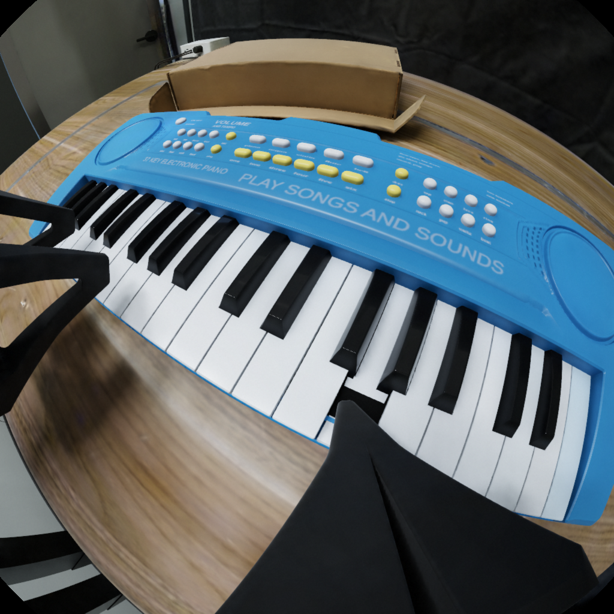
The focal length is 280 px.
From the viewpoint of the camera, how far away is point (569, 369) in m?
0.085

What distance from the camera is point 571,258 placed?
0.097 m

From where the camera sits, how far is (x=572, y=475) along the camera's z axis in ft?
0.208

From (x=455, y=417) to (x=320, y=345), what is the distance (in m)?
0.055

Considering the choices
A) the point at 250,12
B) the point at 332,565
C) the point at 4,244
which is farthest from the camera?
the point at 250,12

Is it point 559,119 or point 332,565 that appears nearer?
point 332,565

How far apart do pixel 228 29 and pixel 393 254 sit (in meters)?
0.968

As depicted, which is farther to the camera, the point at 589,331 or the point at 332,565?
the point at 589,331

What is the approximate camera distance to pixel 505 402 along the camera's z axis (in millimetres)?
81

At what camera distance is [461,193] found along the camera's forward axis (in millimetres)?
117

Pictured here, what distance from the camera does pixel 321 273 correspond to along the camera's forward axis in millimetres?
113

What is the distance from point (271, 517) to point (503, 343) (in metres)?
0.120

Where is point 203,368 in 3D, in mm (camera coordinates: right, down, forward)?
(-38, 22, 96)

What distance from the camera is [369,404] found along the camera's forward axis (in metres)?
0.091

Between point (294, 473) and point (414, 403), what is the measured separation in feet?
0.195

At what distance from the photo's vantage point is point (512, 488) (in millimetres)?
67

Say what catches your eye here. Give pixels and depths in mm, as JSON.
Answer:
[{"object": "cardboard packing box", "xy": [331, 90], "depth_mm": 238}]

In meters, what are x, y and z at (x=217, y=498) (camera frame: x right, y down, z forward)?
(-0.039, 0.083, 0.099)
